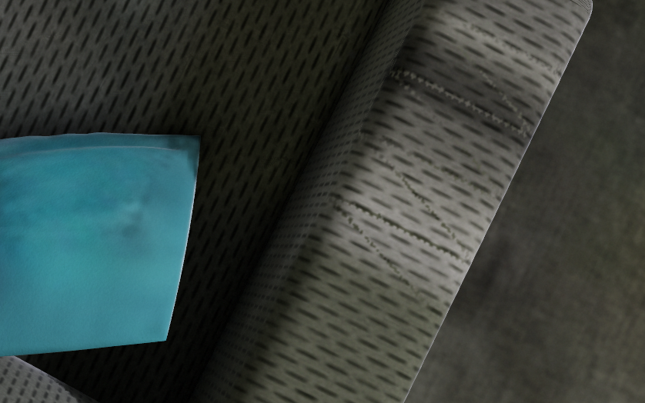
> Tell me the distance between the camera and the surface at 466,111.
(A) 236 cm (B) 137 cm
B
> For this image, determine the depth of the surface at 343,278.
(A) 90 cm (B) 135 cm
B
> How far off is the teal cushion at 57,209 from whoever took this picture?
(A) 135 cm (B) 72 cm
A
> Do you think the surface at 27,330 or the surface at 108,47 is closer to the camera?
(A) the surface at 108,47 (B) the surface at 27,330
B
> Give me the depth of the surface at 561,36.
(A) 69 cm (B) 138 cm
B
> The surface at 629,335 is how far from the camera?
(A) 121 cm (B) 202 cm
B
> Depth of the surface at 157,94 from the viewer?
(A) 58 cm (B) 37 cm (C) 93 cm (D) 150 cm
D
